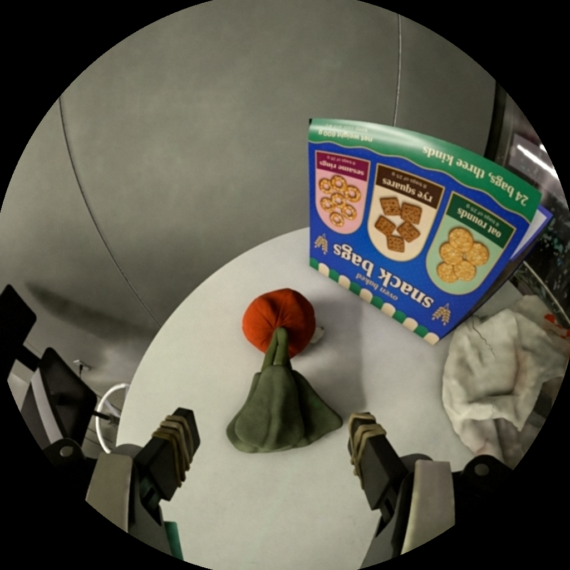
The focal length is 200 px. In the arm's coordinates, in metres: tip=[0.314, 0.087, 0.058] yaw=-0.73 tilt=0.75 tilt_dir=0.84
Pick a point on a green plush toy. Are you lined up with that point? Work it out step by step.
Green plush toy: at (293, 413)
Where the gripper would land, going straight down: (277, 431)
Gap right in the picture ≈ 0.013 m
Gap up in the picture ≈ 0.016 m
Picture right, in the arm's axes = (cos(yaw), sin(yaw)) = (cos(-0.73), sin(-0.73)) = (0.745, -0.667)
Picture up, in the arm's axes = (-sin(yaw), cos(yaw)) = (0.667, 0.745)
Move = gap right × picture right + gap up × picture up = 0.013 × (0.745, -0.667) + 0.016 × (0.667, 0.745) = (0.020, 0.003) m
Goal = tip + move = (0.314, 0.087) + (0.020, 0.003) = (0.334, 0.090) m
Length of the move = √(0.020² + 0.003²) = 0.02022 m
Lined up (within 0.02 m)? 0.02022 ≥ 0.02, so no
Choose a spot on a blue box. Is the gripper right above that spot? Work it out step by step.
Blue box: at (463, 217)
Where the gripper would land, going straight down: (277, 431)
Gap right in the picture ≈ 0.159 m
Gap up in the picture ≈ 0.117 m
Picture right, in the arm's axes = (cos(yaw), sin(yaw)) = (cos(-0.73), sin(-0.73)) = (0.745, -0.667)
Picture up, in the arm's axes = (-sin(yaw), cos(yaw)) = (0.667, 0.745)
Move = gap right × picture right + gap up × picture up = 0.159 × (0.745, -0.667) + 0.117 × (0.667, 0.745) = (0.196, -0.019) m
Goal = tip + move = (0.314, 0.087) + (0.196, -0.019) = (0.510, 0.068) m
Length of the move = √(0.196² + (-0.019)²) = 0.197 m
Lined up (within 0.02 m)? 0.197 ≥ 0.02, so no
